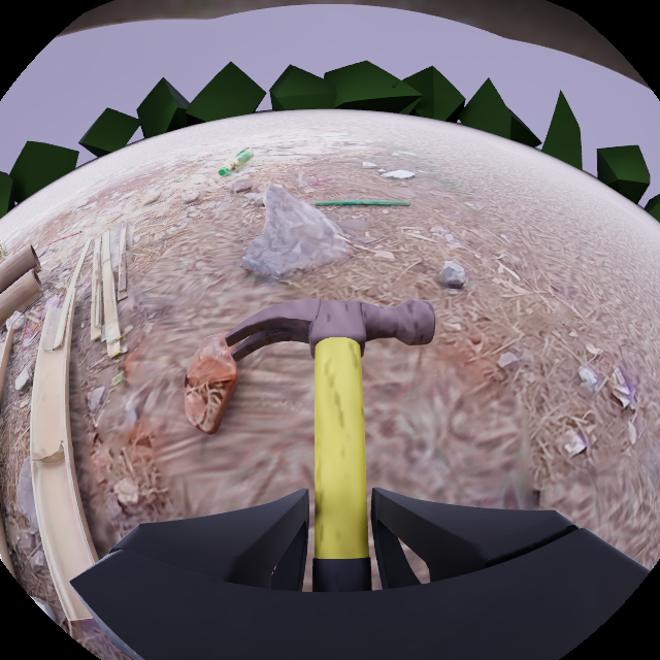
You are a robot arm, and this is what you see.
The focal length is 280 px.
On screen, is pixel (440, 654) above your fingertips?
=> No.
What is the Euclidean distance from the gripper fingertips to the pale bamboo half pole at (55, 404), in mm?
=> Something like 406 millimetres.
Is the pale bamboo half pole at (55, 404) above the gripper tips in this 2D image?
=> Yes.
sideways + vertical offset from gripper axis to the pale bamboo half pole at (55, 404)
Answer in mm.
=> The gripper should go 379 millimetres to the left and 27 millimetres down.
